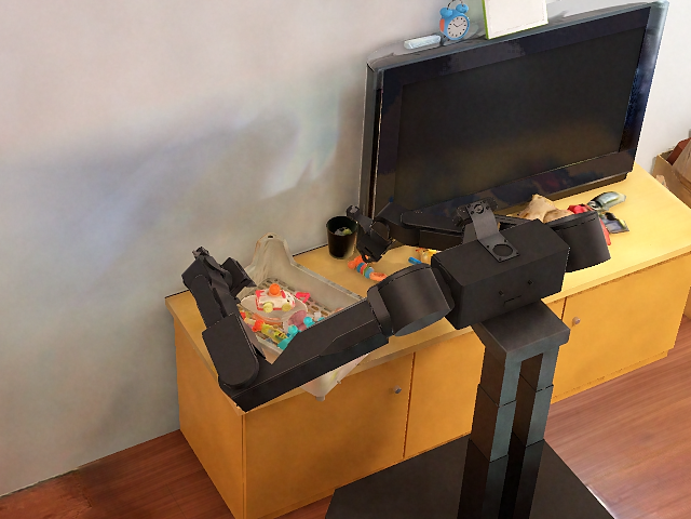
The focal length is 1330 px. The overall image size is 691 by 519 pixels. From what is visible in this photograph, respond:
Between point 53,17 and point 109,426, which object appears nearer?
point 53,17

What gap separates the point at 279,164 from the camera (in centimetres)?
324.2

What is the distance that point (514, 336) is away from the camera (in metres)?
2.623

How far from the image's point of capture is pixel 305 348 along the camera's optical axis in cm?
259.3

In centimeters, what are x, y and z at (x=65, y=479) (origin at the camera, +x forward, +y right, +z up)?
(348.4, -73.5, -57.6)

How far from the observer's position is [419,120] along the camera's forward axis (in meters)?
3.244

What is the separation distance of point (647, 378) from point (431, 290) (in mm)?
1508

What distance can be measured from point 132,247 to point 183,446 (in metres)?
0.687

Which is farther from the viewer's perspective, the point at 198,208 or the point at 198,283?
the point at 198,208

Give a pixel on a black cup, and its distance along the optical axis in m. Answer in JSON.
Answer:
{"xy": [335, 245], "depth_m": 3.420}

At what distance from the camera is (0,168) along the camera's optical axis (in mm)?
2841

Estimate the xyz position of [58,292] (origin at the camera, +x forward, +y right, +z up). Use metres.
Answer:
(3.129, -0.675, -0.078)

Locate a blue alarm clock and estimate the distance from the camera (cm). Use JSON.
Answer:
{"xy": [456, 17], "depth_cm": 316.6}

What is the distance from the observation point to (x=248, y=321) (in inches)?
124.65

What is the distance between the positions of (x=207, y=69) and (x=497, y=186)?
92.7 cm

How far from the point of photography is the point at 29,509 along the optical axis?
3.404 metres

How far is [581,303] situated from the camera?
3509mm

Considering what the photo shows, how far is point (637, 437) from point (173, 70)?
5.505ft

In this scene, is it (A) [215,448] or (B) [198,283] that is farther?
(A) [215,448]
